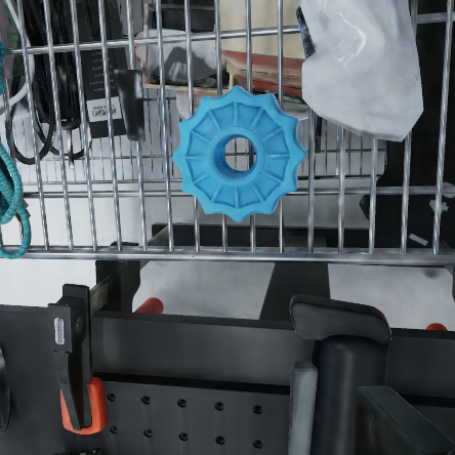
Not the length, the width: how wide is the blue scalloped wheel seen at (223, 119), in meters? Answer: Best guess: 0.074 m.
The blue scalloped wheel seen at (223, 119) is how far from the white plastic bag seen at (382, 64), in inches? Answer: ~3.7 in
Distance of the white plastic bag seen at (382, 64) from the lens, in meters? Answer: 0.277 m or so.
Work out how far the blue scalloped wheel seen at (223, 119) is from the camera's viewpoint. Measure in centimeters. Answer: About 31.0 cm from the camera.
